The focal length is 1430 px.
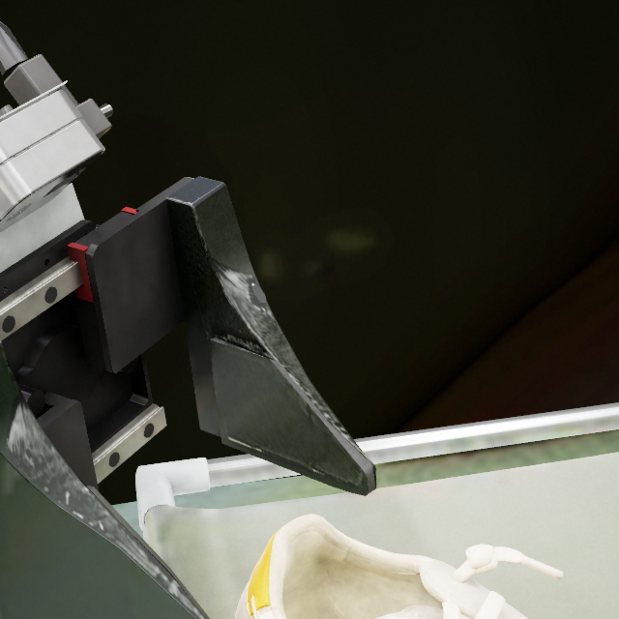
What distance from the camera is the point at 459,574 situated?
448mm

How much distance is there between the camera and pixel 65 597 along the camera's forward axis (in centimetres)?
45.4

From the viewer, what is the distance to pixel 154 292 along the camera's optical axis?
1.666 feet

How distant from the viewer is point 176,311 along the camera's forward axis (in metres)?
0.522

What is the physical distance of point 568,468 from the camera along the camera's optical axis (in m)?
0.608

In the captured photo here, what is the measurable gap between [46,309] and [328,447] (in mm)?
110

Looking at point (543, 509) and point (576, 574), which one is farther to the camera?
point (543, 509)

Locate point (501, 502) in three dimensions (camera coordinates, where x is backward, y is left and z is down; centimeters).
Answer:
(-58.9, -7.9, 7.9)

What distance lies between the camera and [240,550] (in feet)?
1.842

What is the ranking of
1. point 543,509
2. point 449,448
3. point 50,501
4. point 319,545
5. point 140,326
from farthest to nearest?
point 449,448, point 543,509, point 140,326, point 319,545, point 50,501

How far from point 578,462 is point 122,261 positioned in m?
0.232

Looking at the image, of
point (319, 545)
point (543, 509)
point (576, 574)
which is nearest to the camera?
point (319, 545)

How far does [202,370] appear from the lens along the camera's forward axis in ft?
1.754

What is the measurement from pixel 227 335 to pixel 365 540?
4.34 inches

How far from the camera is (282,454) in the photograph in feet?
1.722

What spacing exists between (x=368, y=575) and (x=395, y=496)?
0.115 metres

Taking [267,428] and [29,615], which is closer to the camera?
[29,615]

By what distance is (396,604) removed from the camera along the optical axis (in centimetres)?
48.1

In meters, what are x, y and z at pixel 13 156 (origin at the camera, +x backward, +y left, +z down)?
(-0.422, 0.087, -0.045)

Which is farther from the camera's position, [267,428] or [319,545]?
[267,428]

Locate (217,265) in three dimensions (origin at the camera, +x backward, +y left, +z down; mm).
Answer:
(-505, 33, -16)

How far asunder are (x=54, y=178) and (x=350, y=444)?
147mm

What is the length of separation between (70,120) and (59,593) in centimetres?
14.9
